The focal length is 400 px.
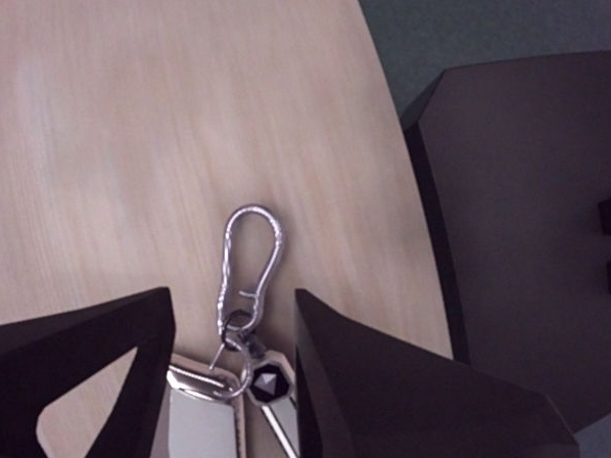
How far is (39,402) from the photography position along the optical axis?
4.1 centimetres

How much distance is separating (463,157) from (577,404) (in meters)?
0.45

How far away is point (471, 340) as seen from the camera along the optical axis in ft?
1.62

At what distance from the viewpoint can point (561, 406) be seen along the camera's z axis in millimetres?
500

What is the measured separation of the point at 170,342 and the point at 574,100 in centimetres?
62.7

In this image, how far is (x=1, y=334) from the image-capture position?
4.2 cm

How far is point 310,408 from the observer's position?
7.8 centimetres

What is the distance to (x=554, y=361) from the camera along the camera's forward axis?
497 millimetres

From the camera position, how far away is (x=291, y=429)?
13.5cm

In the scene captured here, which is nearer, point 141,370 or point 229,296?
point 141,370

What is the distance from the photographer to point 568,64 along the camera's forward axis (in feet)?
1.58

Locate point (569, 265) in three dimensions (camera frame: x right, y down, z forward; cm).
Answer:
(38.5, 5.0, 49.2)

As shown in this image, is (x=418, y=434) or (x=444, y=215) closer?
(x=418, y=434)

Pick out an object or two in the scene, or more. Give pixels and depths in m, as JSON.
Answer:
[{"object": "key fob keychain", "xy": [216, 444], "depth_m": 0.131}]

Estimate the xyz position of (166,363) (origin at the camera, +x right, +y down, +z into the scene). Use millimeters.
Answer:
(-34, 33, 91)

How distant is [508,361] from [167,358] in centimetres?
54.0

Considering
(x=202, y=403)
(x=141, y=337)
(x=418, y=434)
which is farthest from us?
(x=202, y=403)

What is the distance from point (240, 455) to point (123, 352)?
0.09 m
